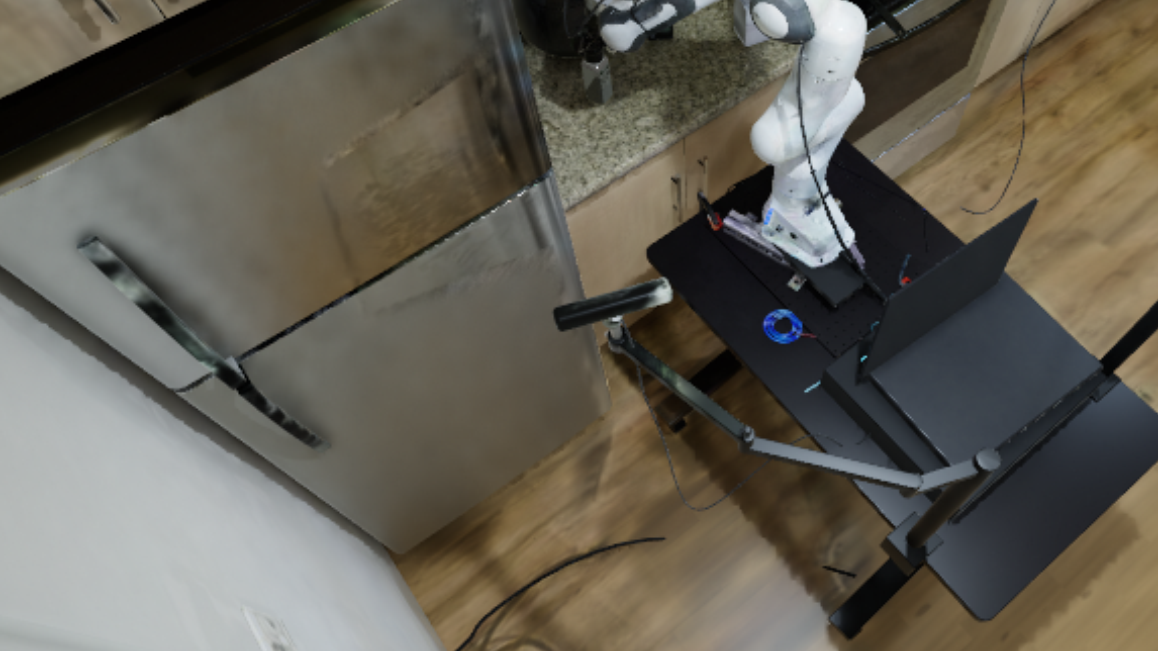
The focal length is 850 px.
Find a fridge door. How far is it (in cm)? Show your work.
Pixel: (184, 187)
Opposite edges: (51, 303), (529, 71)
Size in the image = √((529 - 51)² + (303 - 71)²) = 531 px
Physical size ≈ 73.6 cm
Distance from the camera = focal length · physical size / size in the image = 850 · 73.6 / 531 = 117.8 cm
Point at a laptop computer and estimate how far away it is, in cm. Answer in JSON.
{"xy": [952, 373], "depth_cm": 173.7}
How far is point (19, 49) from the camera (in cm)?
96.0
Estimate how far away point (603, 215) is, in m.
2.162
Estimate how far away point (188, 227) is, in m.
1.172
